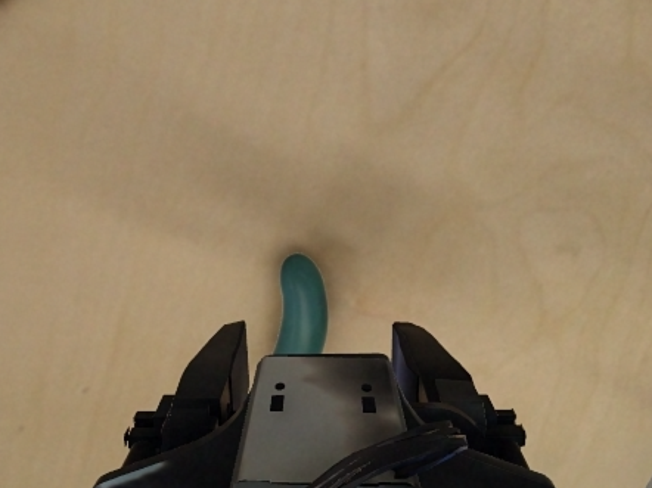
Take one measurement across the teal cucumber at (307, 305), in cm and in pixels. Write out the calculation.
Physical span ≈ 2.2 cm
Endpoints: (281, 303), (328, 308)
Apparent span = sqrt((328 - 281)^2 + (308 - 303)^2) = 47 px
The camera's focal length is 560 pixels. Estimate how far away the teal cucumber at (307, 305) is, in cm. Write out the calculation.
Distance = focal length * physical span / apparent span = 560 * 2.2 / 47 = 26.2 cm
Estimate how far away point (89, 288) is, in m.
0.273
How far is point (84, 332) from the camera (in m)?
0.276
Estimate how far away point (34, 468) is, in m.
0.288
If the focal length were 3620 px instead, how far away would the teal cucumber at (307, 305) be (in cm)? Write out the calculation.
Distance = focal length * physical span / apparent span = 3620 * 2.2 / 47 = 169.4 cm
